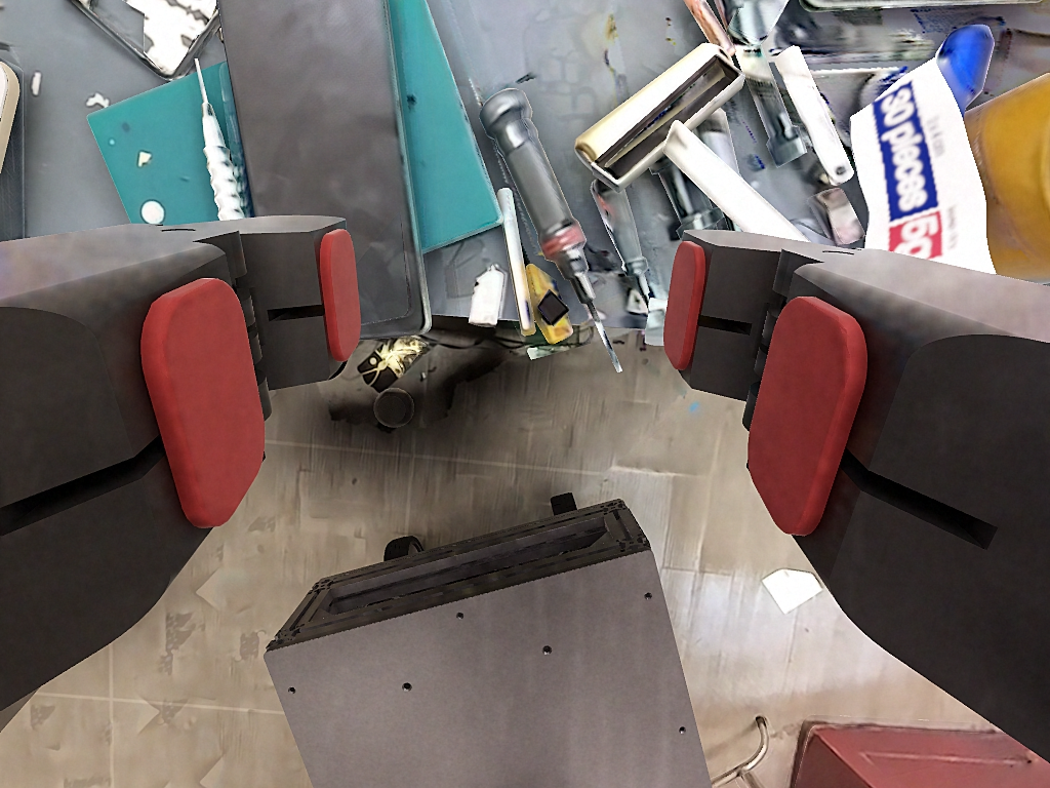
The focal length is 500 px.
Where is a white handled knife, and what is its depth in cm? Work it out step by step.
Position in the image: (825, 151)
Edge pixels: (784, 50), (843, 182)
Apparent span = √((843 - 784)² + (182 - 50)²) = 145 px
Actual span ≈ 6.5 cm
Depth = focal length · actual span / apparent span = 500 · 6.5 / 145 = 22.4 cm
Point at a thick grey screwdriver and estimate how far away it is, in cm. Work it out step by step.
Position in the image: (506, 127)
Edge pixels: (496, 93), (620, 372)
Apparent span = √((620 - 496)² + (372 - 93)²) = 305 px
Actual span ≈ 14.2 cm
Depth = focal length · actual span / apparent span = 500 · 14.2 / 305 = 23.3 cm
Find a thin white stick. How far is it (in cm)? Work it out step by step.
Position in the image: (510, 229)
Edge pixels: (503, 188), (528, 335)
Apparent span = √((528 - 503)² + (335 - 188)²) = 149 px
Actual span ≈ 7.3 cm
Depth = focal length · actual span / apparent span = 500 · 7.3 / 149 = 24.5 cm
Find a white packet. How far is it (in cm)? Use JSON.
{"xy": [916, 161], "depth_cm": 23.3}
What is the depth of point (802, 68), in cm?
22.4
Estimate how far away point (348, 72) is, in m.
0.22
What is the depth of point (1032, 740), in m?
0.05
